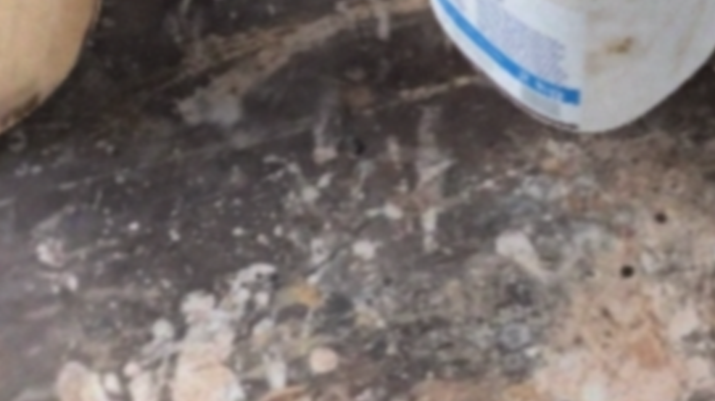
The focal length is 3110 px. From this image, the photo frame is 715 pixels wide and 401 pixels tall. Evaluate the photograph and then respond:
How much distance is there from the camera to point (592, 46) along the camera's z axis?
1.268 meters

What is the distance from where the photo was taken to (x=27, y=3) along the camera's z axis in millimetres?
1350

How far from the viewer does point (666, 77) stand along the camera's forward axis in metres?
1.321

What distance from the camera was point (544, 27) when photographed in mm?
1266

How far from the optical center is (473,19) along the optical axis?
1.313 m

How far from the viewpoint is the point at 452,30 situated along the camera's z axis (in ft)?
4.410

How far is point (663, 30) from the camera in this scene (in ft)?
4.201

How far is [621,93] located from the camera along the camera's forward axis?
1309mm

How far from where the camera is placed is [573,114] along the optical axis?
132.2cm
